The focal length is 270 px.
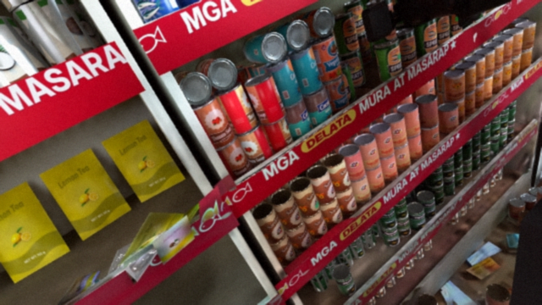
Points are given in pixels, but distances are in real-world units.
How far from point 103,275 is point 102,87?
328 millimetres

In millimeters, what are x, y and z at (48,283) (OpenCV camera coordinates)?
(-412, 242, 496)

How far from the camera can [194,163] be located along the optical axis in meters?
0.408

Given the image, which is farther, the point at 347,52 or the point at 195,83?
the point at 347,52

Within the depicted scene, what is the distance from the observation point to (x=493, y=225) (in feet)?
3.876

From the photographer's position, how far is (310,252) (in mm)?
635

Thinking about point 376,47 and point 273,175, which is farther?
point 376,47

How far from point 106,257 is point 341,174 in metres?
0.524

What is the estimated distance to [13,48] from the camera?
0.336 metres

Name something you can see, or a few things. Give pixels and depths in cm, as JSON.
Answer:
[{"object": "red can", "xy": [245, 114], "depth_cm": 48.6}]

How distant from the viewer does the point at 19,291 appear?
507 millimetres

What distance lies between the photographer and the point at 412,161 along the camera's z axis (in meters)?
0.806

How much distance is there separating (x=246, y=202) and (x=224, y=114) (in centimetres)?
16.7

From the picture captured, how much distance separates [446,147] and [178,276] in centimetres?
87.3

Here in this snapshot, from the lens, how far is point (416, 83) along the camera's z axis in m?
0.637

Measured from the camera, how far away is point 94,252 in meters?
0.524

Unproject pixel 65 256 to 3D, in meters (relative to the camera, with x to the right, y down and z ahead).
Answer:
(-0.424, 0.214, 0.552)
